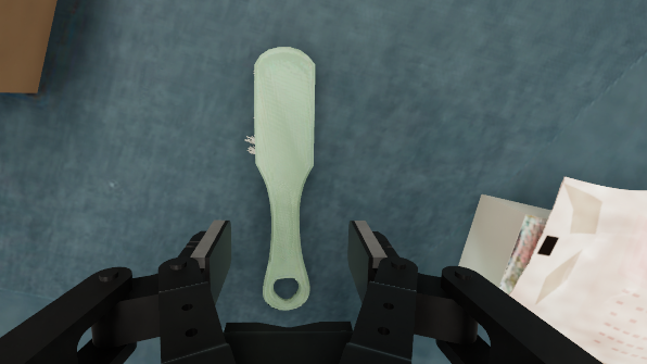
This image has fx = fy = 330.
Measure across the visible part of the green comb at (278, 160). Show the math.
Real span ≈ 16.4 cm
Endpoints: (275, 308), (282, 46)
Span in pixels = √((282 - 275)² + (308 - 46)²) = 262 px
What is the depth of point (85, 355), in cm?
9.3
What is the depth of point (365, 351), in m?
0.062
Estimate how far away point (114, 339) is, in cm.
9.6
